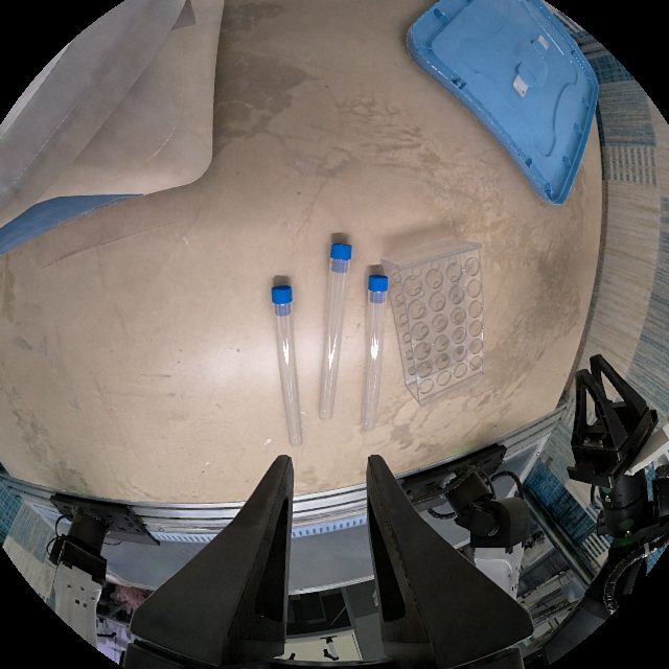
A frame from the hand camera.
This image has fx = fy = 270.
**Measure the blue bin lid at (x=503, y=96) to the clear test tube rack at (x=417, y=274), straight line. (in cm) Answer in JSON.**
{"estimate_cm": 21.8}

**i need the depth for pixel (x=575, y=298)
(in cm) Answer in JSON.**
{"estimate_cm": 29.1}

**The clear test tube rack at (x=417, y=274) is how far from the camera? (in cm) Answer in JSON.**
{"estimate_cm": 18.5}

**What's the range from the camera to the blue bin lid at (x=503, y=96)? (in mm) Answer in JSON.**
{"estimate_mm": 155}

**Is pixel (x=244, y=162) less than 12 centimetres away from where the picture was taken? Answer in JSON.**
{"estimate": false}

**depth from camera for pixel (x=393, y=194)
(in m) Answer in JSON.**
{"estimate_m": 0.191}

